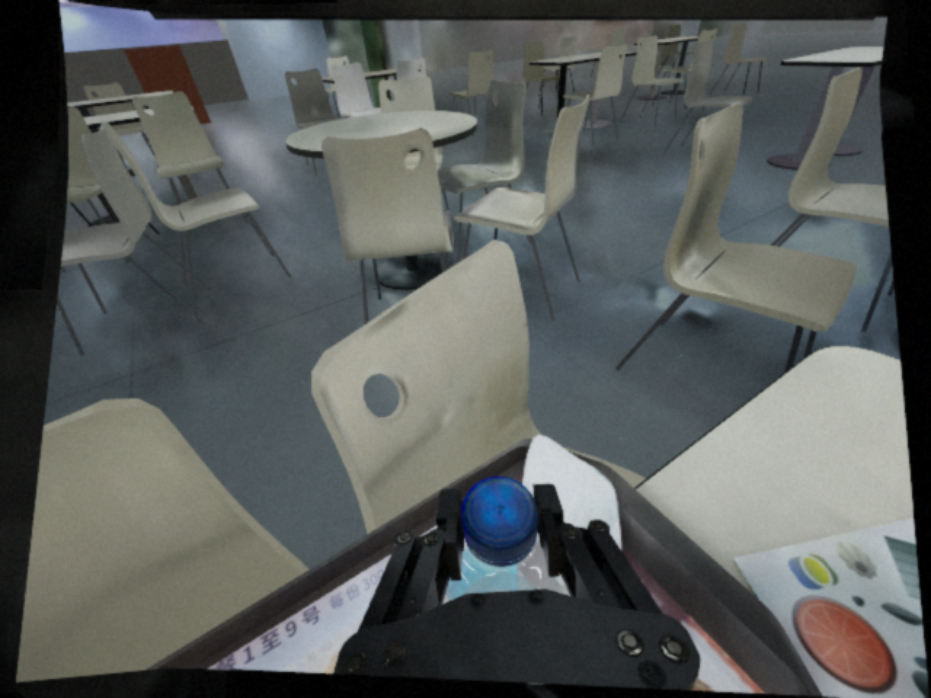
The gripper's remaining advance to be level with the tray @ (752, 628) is 6.0 centimeters.
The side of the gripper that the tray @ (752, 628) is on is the right.
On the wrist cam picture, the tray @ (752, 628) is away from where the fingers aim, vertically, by 16.2 centimeters down.
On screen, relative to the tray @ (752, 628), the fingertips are higher.
